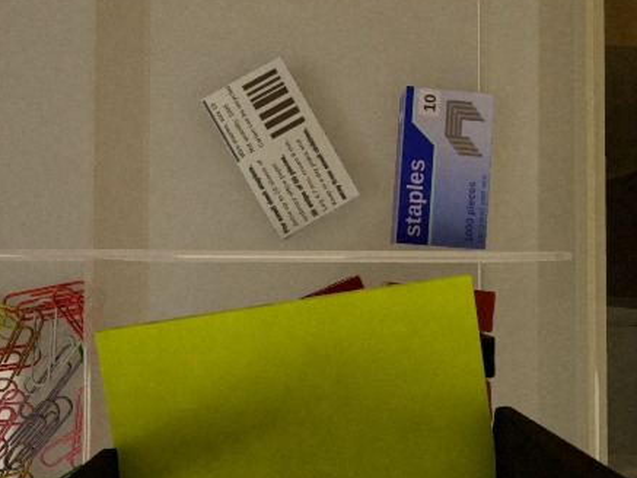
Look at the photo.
> Which is nearer to the camera, would you say: the white staple box at 251,105 or the surface at 284,452?
surface at 284,452
> Which is nearer to the camera, would you say: the surface at 303,306 or the surface at 314,143?
surface at 303,306
> Which is nearer to the camera, would you say: the surface at 610,462 or the surface at 203,469?
surface at 203,469
> Could you estimate how far the surface at 430,325 is from the camera? Measure in centimetres. Just the number.
10.9
> What is the depth value of the surface at 309,322? Measure in centimetres. Just the number.
10.8
> Give an estimate of the distance between the white staple box at 251,105 and the surface at 314,143. Measure in centimetres. Just the number.
2.3
